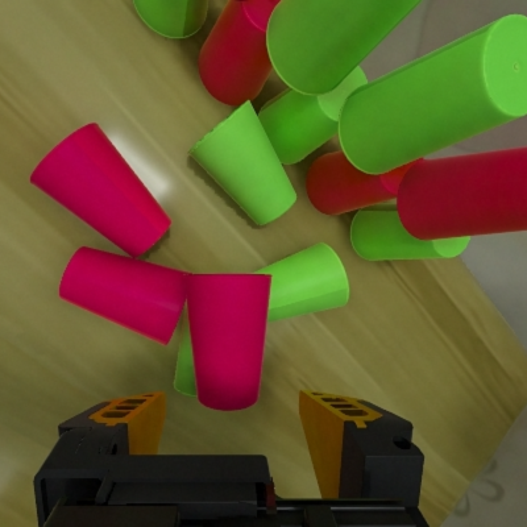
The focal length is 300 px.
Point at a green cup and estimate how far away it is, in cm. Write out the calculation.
Position in the image: (262, 195)
Edge pixels: (217, 125), (288, 208)
Apparent size = √((288 - 217)² + (208 - 125)²) = 109 px
Physical size ≈ 8.3 cm
Distance from the camera = focal length × physical size / apparent size = 300 × 8.3 / 109 = 22.8 cm
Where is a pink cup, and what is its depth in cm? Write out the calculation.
Position in the image: (223, 366)
Edge pixels: (227, 274), (227, 410)
Apparent size = 410 - 274 = 136 px
Physical size ≈ 8.4 cm
Distance from the camera = focal length × physical size / apparent size = 300 × 8.4 / 136 = 18.5 cm
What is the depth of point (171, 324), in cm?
21.1
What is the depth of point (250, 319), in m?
0.18
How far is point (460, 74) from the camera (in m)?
0.13
